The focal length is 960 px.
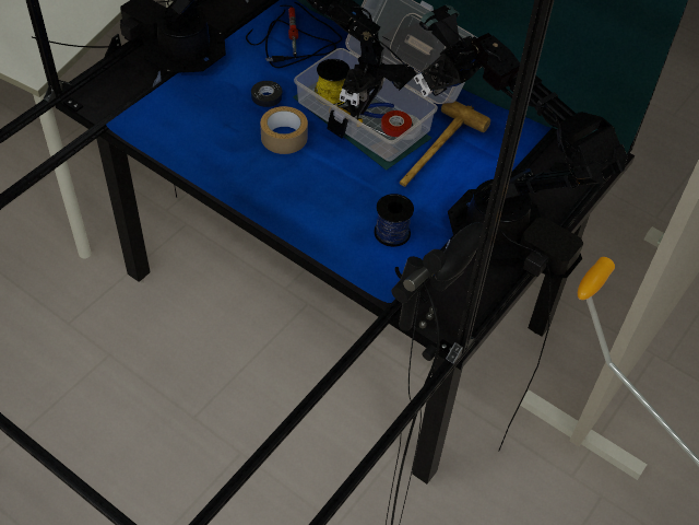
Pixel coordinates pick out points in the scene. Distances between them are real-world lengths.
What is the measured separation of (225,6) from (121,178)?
1.789 ft

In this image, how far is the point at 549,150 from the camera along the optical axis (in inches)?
90.35

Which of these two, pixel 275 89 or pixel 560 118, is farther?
pixel 275 89

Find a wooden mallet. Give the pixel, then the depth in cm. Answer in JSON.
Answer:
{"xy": [466, 113], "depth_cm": 230.7}

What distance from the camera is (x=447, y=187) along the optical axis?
2.203 meters

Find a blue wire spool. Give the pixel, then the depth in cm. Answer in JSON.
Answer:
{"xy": [400, 221], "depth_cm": 202.1}

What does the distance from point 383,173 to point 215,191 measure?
1.280 ft

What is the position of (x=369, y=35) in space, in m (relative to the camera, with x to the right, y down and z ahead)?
(0.045, -0.505, 2.133)

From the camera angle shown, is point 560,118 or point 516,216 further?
point 516,216

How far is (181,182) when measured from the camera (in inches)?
85.90

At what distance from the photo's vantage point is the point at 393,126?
2.264 meters

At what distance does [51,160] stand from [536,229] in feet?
3.613

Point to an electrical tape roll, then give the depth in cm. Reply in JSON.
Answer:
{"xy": [273, 100], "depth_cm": 233.5}

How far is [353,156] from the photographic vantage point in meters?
2.253

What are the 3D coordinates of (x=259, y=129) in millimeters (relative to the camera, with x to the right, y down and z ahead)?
(-216, -319, 2297)

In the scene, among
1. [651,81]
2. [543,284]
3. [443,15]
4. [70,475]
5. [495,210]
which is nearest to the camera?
[495,210]

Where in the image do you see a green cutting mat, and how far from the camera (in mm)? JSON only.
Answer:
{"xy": [382, 163], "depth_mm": 2240}

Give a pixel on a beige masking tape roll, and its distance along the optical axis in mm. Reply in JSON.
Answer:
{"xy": [270, 137], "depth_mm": 2217}

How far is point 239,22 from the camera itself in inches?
99.44

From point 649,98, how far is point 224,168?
0.975m

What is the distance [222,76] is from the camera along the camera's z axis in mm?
2412

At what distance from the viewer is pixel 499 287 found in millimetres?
2030
